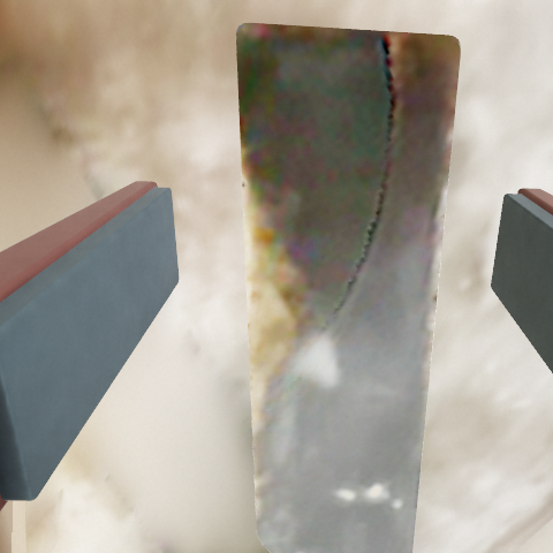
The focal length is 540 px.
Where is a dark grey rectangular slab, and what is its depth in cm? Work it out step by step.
Pixel: (370, 202)
Edge pixels: (246, 288), (438, 288)
Apparent span = 438 - 246 = 192 px
True span ≈ 4.6 cm
Distance from the camera = focal length · true span / apparent span = 540 · 4.6 / 192 = 12.9 cm
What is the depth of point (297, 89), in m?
0.115
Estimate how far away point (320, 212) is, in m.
0.124
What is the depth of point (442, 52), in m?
0.111
